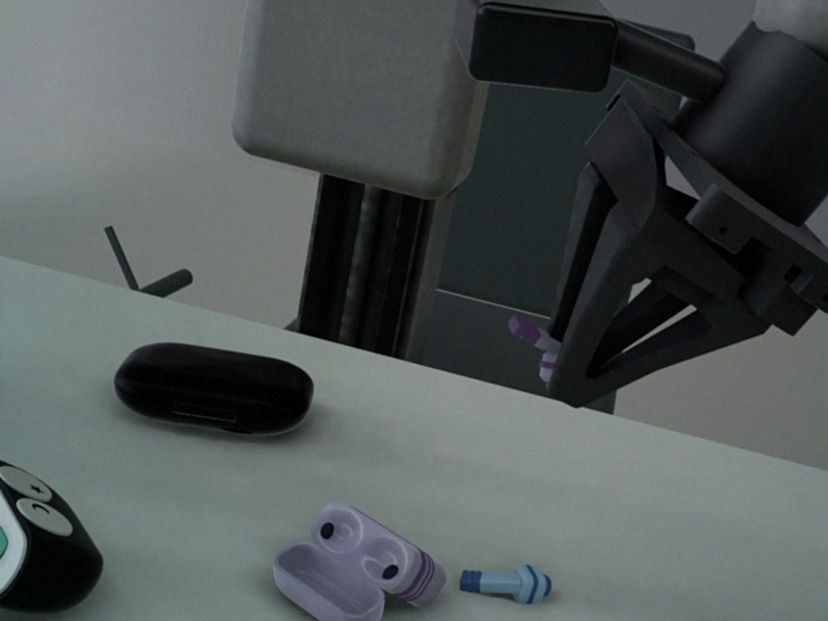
(1) which of the black earbud case at x=174, y=386 and the light blue earbud at x=529, y=583 does the camera see from farther away
Solution: The black earbud case
(2) Any idea how far the lavender earbud case at x=369, y=554 is from the black earbud case at x=174, y=386? No need to be exact.
Solution: About 6 in
(3) What depth would a depth sensor at the camera report for the lavender earbud case at x=369, y=554? No need to be exact.
Solution: About 15 in
(4) What's the span of the black earbud case at x=174, y=386 along its longest direction? No need to be exact.
Solution: About 4 in
(5) Tell me the distance from the camera to the lavender earbud at x=528, y=329. No need to be exact.
Solution: About 14 in
